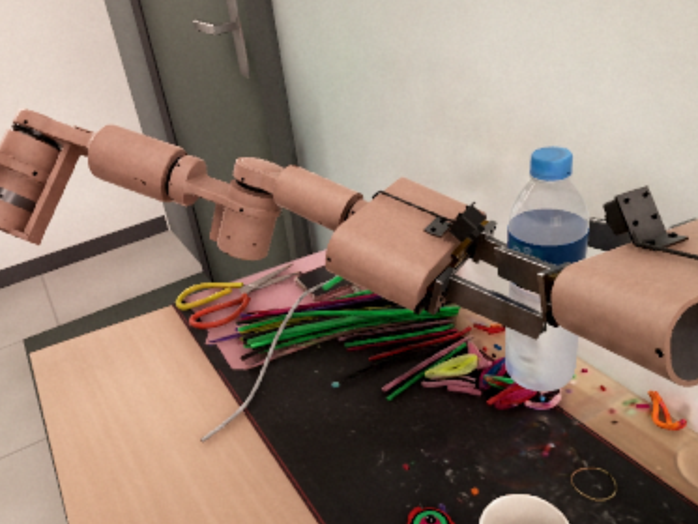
[request] what is distance of the scissors at pixel (255, 285) to the camera
A) 1368 mm
B) 1939 mm
C) 681 mm
D) 965 mm
[reply] D
[request] What distance separates the spot at pixel (648, 257) from the camera?
A) 406 mm
B) 207 mm
C) 290 mm
D) 148 mm
[reply] A
[request] Depth-wise, which is further back, the spot at pixel (92, 461) or the spot at pixel (581, 489)?
A) the spot at pixel (92, 461)
B) the spot at pixel (581, 489)
[reply] A
[request] how far away is the spot at pixel (691, 494) from the camera in this shot
A) 588 mm
B) 1286 mm
[reply] A
